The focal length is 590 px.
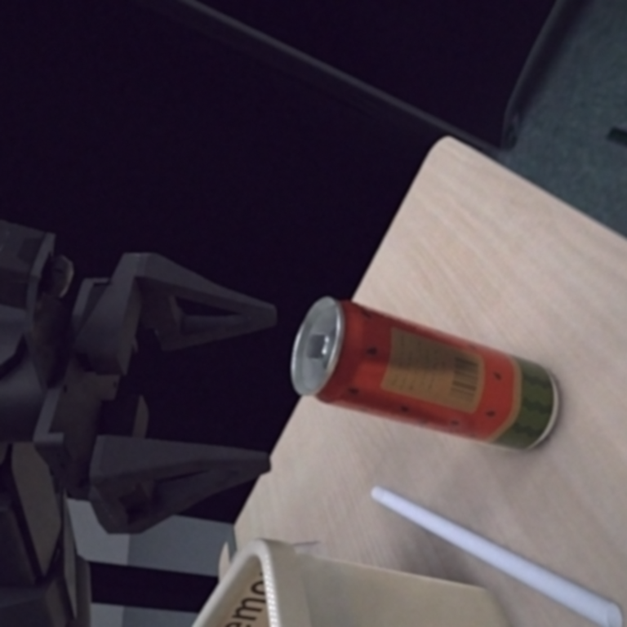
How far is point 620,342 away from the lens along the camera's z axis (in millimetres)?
317

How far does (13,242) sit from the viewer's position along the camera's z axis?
23.8cm

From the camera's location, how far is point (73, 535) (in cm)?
53.2

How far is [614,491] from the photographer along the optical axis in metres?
0.296

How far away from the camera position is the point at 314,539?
56.4 centimetres

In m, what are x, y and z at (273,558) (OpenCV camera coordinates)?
(-0.020, 0.118, 0.288)

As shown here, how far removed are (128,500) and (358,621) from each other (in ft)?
0.406

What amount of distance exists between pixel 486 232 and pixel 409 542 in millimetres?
238

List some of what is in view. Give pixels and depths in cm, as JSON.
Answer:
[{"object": "red soda can", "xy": [406, 372], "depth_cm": 29.9}, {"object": "white drinking straw", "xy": [607, 617], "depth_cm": 28.0}]

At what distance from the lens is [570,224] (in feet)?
1.234

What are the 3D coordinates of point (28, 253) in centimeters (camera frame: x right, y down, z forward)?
(-11.4, -2.4, 23.8)

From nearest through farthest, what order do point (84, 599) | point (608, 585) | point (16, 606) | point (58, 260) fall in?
point (58, 260), point (608, 585), point (16, 606), point (84, 599)

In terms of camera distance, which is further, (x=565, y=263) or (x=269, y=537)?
(x=269, y=537)

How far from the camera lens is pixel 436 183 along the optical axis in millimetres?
546

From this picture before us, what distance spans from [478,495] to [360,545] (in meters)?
0.147

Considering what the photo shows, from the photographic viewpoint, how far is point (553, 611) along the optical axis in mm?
308

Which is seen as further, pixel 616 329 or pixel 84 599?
pixel 84 599

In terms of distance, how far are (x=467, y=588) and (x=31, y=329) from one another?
27.3 centimetres
